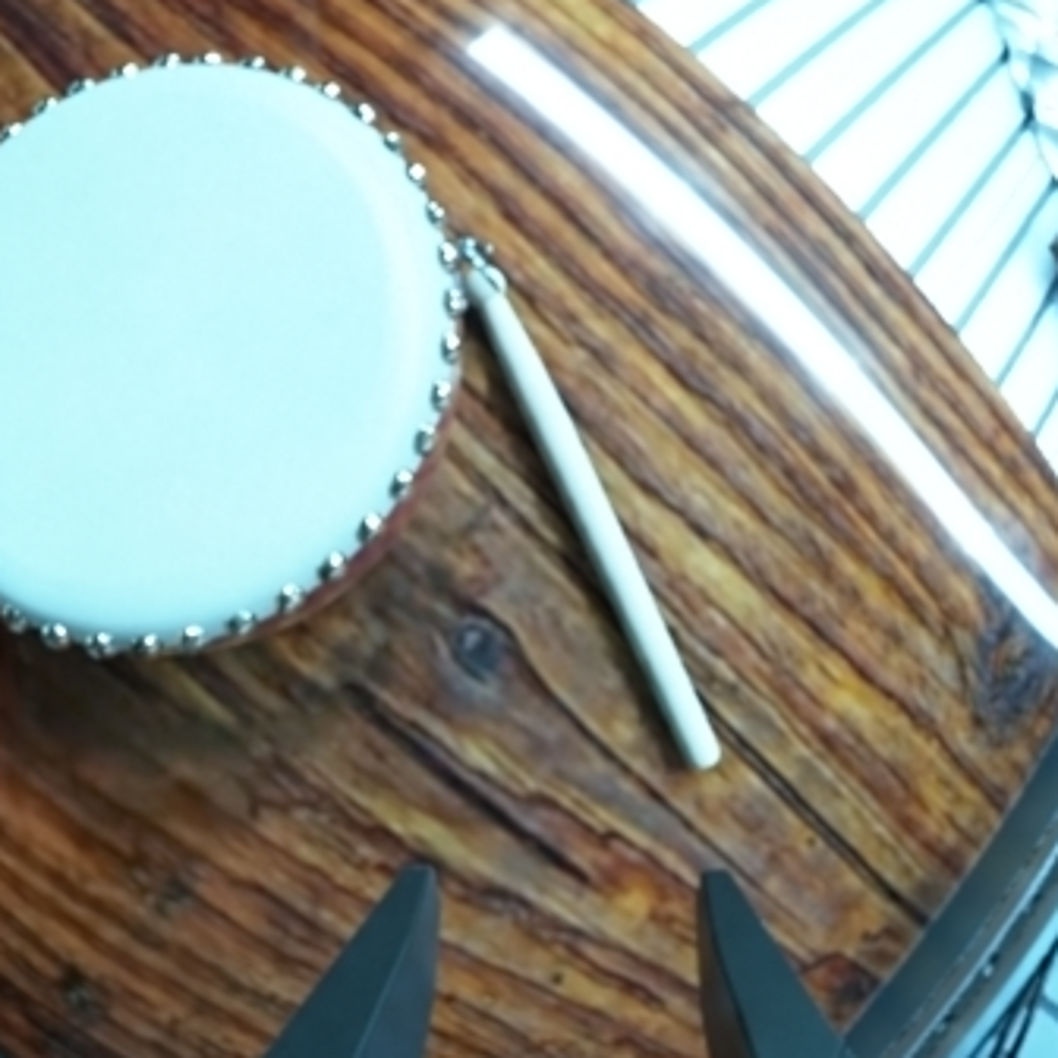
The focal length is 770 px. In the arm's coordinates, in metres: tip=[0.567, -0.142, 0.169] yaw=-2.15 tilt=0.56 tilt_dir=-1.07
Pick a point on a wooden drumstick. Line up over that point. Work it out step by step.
Wooden drumstick: at (609, 562)
Spot straight below the gripper: (441, 667)
Error right in the picture ≈ 0.064 m
Error up in the picture ≈ 0.042 m
Picture right, in the arm's axes = (cos(yaw), sin(yaw)) = (cos(-2.15), sin(-2.15)) = (-0.547, -0.837)
Picture up, in the arm's axes = (-sin(yaw), cos(yaw)) = (0.837, -0.547)
Move = error right · picture right + error up · picture up = 0.064 · (-0.547, -0.837) + 0.042 · (0.837, -0.547) = (0.000, -0.077) m
Goal = tip + move = (0.567, -0.142) + (0.000, -0.077) = (0.567, -0.219) m
Distance to move = √(0.000² + (-0.077)²) = 0.077 m
Lined up already (within 0.02 m)? 0.077 ≥ 0.02, so no
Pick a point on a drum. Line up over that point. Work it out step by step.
Drum: at (259, 269)
Spot straight below the gripper: (441, 667)
Error right in the picture ≈ -0.055 m
Error up in the picture ≈ 0.117 m
Picture right, in the arm's axes = (cos(yaw), sin(yaw)) = (cos(-2.15), sin(-2.15)) = (-0.547, -0.837)
Picture up, in the arm's axes = (-sin(yaw), cos(yaw)) = (0.837, -0.547)
Move = error right · picture right + error up · picture up = -0.055 · (-0.547, -0.837) + 0.117 · (0.837, -0.547) = (0.128, -0.018) m
Goal = tip + move = (0.567, -0.142) + (0.128, -0.018) = (0.695, -0.160) m
Distance to move = √(0.128² + (-0.018)²) = 0.129 m
Lined up already (within 0.02 m)? 0.129 ≥ 0.02, so no
